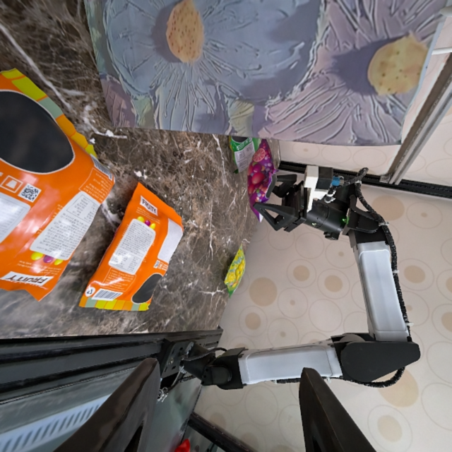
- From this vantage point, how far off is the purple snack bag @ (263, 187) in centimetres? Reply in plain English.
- The distance from the camera to the purple snack bag @ (263, 187) is 45.4 cm.
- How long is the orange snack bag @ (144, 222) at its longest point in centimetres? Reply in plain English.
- The estimated length of the orange snack bag @ (144, 222) is 15.9 cm.
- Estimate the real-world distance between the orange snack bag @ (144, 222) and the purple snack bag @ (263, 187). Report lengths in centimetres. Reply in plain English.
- The real-world distance between the orange snack bag @ (144, 222) and the purple snack bag @ (263, 187) is approximately 24.5 cm.
